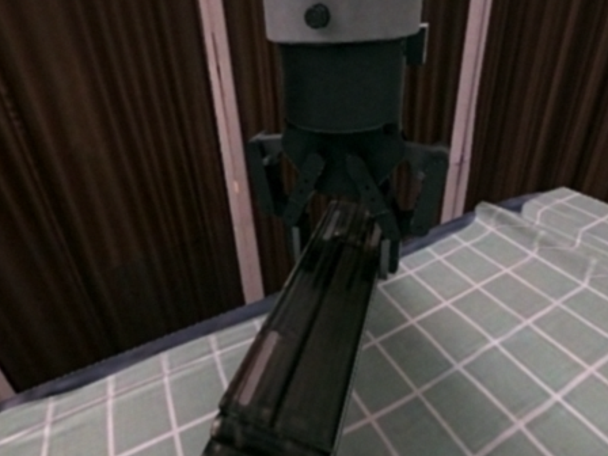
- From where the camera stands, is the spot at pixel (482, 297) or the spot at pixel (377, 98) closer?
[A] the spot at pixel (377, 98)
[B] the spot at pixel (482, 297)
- [A] the spot at pixel (377, 98)
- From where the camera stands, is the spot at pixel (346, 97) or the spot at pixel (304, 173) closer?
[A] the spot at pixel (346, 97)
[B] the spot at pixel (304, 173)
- [A] the spot at pixel (346, 97)
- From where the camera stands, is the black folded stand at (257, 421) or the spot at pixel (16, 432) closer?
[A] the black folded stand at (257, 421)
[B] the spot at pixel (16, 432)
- [A] the black folded stand at (257, 421)
